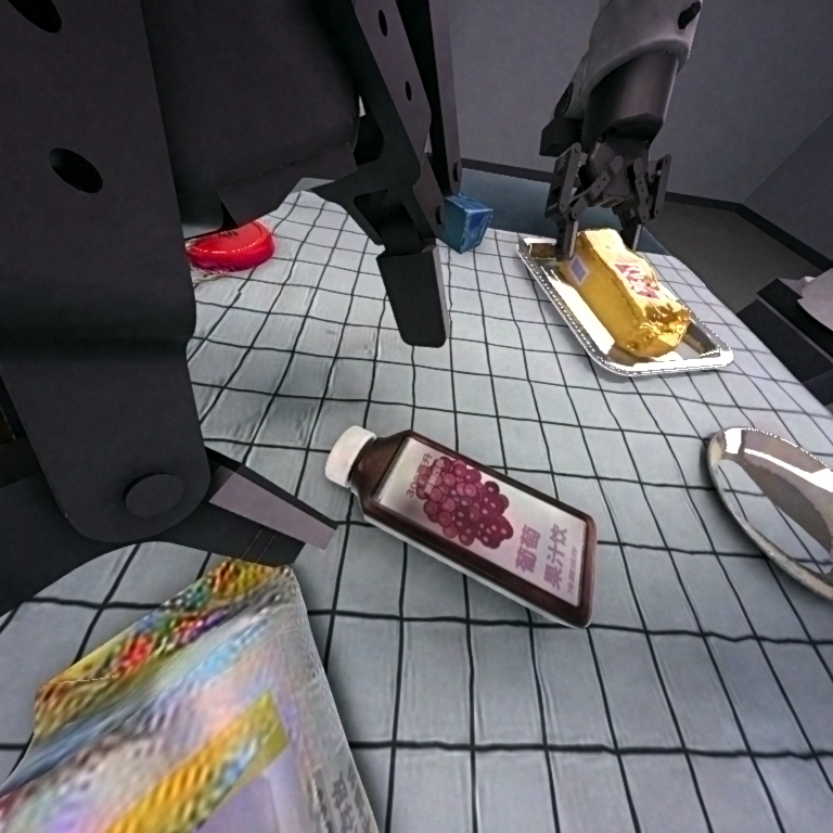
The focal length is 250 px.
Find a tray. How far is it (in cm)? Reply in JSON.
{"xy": [710, 354], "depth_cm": 27.6}
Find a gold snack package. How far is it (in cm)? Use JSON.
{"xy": [619, 278], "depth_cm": 27.2}
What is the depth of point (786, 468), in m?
0.216
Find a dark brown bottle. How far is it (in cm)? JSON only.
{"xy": [503, 516], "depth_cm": 13.3}
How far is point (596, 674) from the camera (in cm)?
13.5
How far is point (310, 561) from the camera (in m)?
0.144
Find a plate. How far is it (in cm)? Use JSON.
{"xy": [751, 448], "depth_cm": 22.1}
